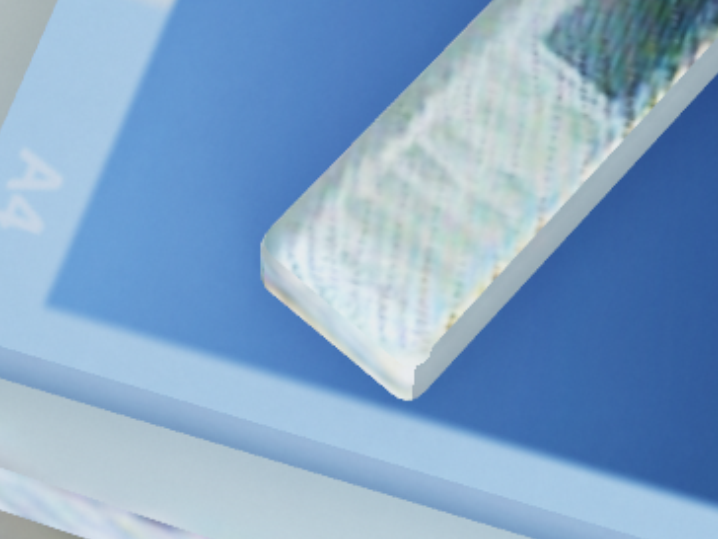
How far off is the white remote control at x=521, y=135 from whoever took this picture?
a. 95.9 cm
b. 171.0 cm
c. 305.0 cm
a.
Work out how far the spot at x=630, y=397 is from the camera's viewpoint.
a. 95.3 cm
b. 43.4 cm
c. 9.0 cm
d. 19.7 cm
a.
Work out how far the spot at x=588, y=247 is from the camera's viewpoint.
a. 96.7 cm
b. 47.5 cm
a.
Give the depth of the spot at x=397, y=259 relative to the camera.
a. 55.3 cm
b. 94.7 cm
b.
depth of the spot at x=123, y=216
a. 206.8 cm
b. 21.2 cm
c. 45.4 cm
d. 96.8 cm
d.
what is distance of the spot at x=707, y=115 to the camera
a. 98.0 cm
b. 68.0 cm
a.
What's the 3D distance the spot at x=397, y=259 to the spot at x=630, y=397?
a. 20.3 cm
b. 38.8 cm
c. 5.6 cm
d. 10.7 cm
c.
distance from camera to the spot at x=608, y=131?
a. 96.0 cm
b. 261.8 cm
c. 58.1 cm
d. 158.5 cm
a.
